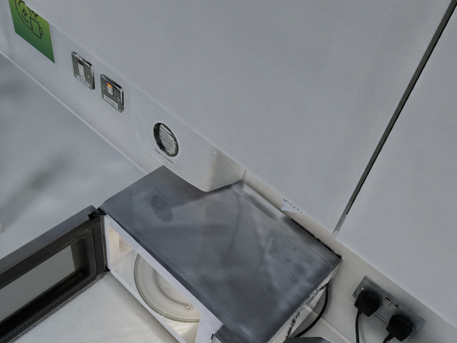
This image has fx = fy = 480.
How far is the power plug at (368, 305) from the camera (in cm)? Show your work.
True span ≈ 4.6 cm
Opposite edges: (357, 297), (375, 311)
Apparent span = √((375 − 357)² + (311 − 297)²) = 23 px
Distance from the camera = focal length × true span ÷ apparent span = 480 × 4.6 ÷ 23 = 96.0 cm
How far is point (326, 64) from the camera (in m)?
0.43
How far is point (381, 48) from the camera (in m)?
0.39
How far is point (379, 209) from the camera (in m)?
0.47
